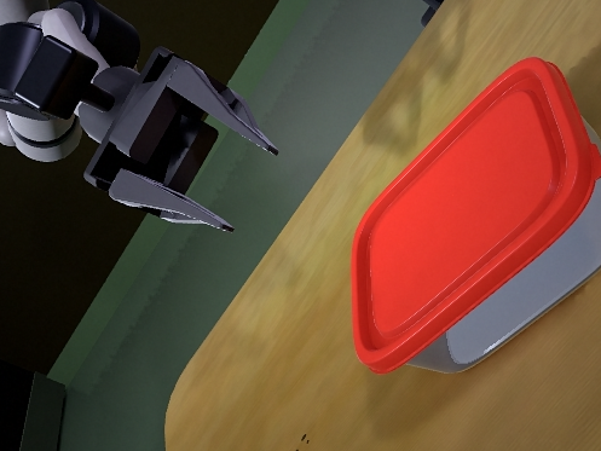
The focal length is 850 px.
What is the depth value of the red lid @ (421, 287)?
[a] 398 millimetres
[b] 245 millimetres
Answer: a
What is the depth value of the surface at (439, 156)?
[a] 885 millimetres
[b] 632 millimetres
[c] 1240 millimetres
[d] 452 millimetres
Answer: d
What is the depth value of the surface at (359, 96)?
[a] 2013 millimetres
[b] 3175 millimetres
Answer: a
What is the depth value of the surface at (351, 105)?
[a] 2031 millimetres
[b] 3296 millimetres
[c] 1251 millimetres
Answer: a
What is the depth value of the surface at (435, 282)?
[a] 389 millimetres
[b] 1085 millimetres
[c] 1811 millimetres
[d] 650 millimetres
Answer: a
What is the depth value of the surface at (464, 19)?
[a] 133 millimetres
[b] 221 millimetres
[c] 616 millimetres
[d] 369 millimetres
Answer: c
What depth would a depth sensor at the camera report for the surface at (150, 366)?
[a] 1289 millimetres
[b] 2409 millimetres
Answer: b
